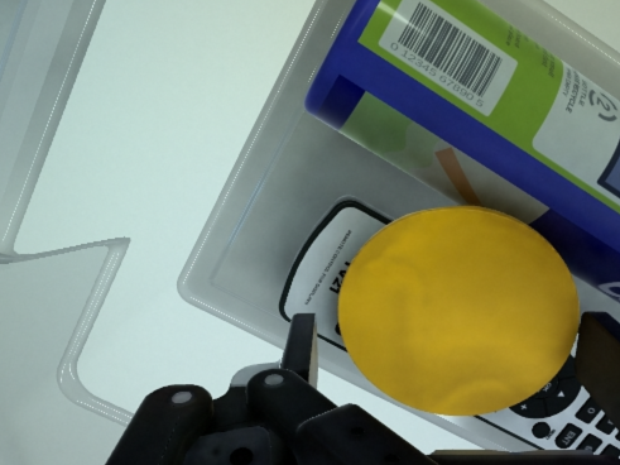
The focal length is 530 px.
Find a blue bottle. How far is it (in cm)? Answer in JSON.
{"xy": [481, 149], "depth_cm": 14.2}
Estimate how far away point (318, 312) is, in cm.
18.5
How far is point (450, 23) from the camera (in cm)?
13.3
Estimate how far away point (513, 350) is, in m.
0.164
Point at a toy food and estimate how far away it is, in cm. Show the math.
Position in the image: (408, 316)
Edges: (338, 310), (579, 310)
Size in the image = 579 − 338 = 241 px
Physical size ≈ 7.2 cm
Depth = focal length × physical size ÷ size in the image = 530 × 7.2 ÷ 241 = 15.8 cm
